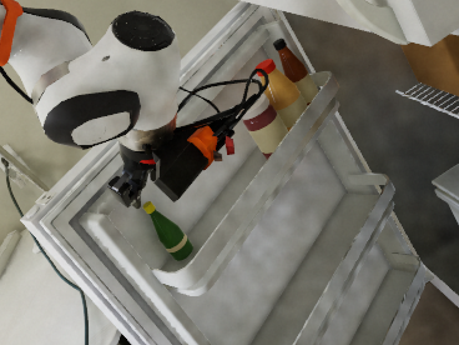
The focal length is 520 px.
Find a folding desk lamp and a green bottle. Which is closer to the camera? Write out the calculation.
Folding desk lamp: at (44, 188), depth ~ 145.2 cm
Green bottle: at (176, 243), depth ~ 92.8 cm
Compare the depths: 92.8 < 145.2
Closer: green bottle
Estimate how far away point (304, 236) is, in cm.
120.7
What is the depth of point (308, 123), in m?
1.00
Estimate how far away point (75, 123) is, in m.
0.56
